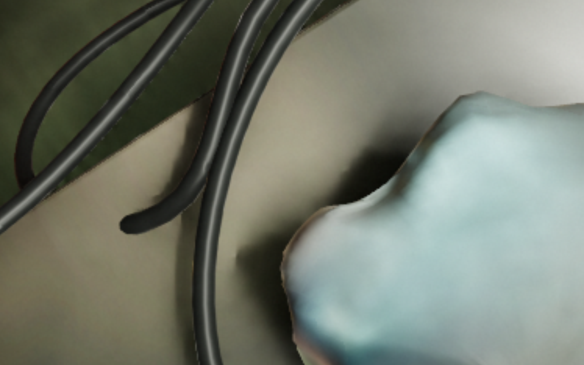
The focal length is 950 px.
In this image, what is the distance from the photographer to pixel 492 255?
16.0cm

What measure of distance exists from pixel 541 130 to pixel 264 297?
0.221ft

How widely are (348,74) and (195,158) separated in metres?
0.039

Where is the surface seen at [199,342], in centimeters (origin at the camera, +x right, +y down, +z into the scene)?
(-1.8, 3.2, 18.6)

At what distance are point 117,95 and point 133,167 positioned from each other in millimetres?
16

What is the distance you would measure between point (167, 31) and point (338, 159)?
45 mm

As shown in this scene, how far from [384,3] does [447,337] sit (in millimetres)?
80

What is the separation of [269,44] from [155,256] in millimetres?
51

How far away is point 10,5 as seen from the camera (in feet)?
3.156

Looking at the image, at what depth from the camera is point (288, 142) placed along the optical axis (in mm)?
202

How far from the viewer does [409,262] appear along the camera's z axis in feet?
0.531

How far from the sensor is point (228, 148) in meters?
0.187

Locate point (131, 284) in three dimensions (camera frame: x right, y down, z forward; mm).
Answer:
(-34, 22, 200)

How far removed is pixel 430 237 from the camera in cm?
16.3

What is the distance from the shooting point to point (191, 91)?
964 mm

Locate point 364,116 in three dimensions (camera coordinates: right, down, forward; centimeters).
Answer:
(1.5, -1.4, 20.3)

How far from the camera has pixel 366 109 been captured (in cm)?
20.3

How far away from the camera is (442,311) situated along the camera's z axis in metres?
0.158
